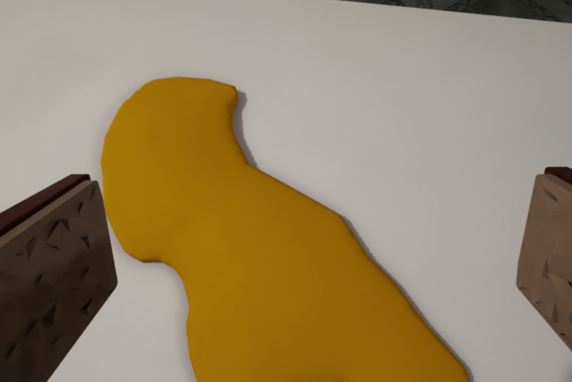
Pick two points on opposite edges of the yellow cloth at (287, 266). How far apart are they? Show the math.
True size ≈ 15.4 cm
Edge pixels: (188, 348), (345, 220)
Apparent size = √((345 - 188)² + (348 - 220)²) = 203 px
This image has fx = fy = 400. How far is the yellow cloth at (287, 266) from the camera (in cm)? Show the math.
Depth = focal length × true size / apparent size = 400 × 15.4 / 203 = 30.3 cm
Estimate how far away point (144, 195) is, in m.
0.33
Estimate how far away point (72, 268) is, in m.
0.06
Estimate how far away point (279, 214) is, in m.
0.32
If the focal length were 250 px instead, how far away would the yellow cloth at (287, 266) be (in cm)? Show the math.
Depth = focal length × true size / apparent size = 250 × 15.4 / 203 = 19.0 cm
